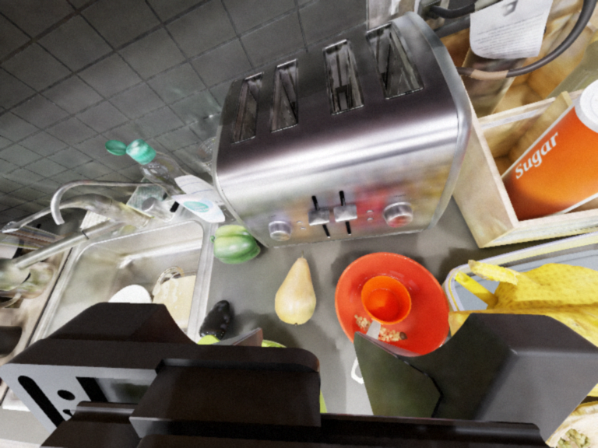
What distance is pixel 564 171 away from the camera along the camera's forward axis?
18.6 cm

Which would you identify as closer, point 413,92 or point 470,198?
point 413,92

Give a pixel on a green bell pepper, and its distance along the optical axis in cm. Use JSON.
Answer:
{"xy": [230, 246], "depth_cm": 35.2}

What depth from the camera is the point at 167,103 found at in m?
0.398

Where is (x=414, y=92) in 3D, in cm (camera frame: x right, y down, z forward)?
(11.4, -12.9, 19.3)

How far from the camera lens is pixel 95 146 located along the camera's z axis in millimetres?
479

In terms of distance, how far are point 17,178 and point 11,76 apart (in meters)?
0.394

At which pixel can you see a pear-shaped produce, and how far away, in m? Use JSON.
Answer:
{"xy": [290, 308], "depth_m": 0.288}

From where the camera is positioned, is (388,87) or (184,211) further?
(184,211)

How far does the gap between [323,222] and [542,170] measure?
9.06 inches

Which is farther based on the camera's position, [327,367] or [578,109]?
[327,367]

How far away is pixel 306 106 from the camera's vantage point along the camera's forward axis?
233mm

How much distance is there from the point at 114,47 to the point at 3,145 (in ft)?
1.431

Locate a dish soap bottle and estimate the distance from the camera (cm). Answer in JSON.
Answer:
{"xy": [201, 190], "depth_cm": 36.1}

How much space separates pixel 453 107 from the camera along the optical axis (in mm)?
178

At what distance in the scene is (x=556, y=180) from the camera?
19.5 cm

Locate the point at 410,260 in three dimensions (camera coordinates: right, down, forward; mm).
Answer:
(157, 51, 274)

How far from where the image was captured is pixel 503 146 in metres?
0.316

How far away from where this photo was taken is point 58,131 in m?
0.436

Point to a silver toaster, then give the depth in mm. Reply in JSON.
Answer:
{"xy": [287, 180], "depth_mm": 231}

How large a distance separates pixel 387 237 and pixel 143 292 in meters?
0.722
